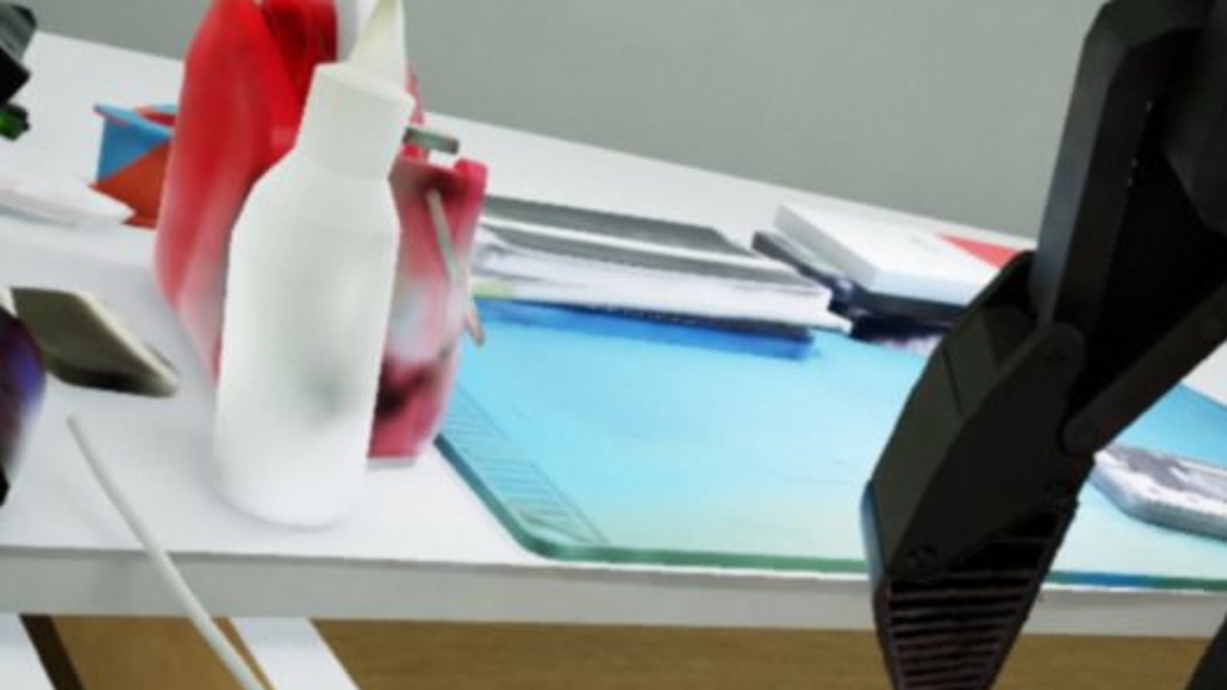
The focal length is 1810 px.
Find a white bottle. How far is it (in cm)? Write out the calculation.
Pixel: (295, 382)
Endpoints: (275, 521), (326, 163)
Size in the image = √((326 - 275)² + (521 - 163)²) = 362 px
True size ≈ 8.4 cm
Depth = focal length × true size / size in the image = 1810 × 8.4 / 362 = 42.0 cm
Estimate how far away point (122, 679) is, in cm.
50.0
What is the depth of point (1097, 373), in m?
0.282
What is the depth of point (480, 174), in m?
0.464
